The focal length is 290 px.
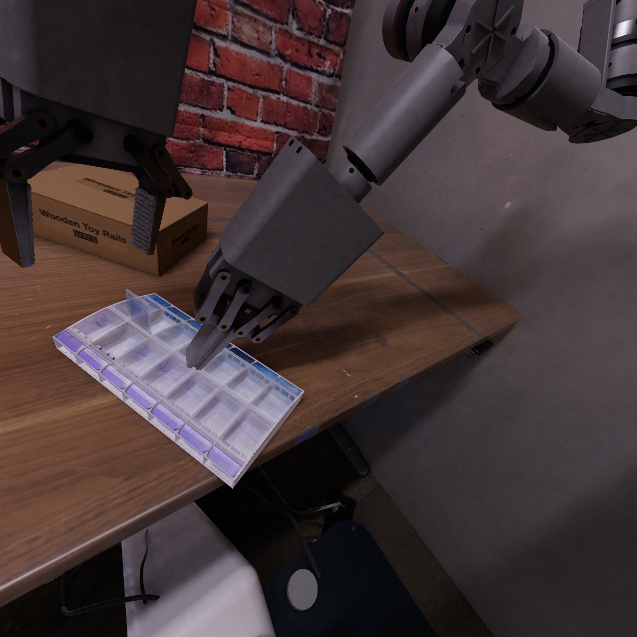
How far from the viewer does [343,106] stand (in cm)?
97.0

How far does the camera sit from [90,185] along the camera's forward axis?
0.421 metres

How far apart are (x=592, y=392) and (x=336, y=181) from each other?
2.466 feet

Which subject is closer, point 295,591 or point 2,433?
point 2,433

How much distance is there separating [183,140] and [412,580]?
1472mm

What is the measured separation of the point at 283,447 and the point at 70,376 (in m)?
0.212

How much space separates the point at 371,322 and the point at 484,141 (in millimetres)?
557

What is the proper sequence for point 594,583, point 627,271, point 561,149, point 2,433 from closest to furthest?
point 2,433 < point 627,271 < point 561,149 < point 594,583

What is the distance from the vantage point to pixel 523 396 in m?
0.722

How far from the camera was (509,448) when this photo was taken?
0.769 m

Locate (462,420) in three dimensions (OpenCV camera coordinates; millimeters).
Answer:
(422, 300, 858)

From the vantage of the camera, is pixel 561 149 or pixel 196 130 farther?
pixel 196 130

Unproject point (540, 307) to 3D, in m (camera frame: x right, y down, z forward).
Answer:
(0.503, -0.025, 0.661)

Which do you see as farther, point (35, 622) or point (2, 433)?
point (35, 622)

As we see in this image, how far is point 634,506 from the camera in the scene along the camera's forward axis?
23.73 inches

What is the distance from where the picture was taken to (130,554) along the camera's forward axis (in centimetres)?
69.6

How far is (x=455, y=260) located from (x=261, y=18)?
0.744m

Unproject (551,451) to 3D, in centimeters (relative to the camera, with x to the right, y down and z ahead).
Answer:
(55.7, 31.7, 69.9)

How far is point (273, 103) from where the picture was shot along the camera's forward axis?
31.15 inches

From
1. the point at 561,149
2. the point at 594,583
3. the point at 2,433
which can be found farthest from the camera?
the point at 594,583

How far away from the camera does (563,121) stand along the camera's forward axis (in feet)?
0.961

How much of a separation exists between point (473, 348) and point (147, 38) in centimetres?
59.3

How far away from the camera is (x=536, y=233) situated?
2.107 feet
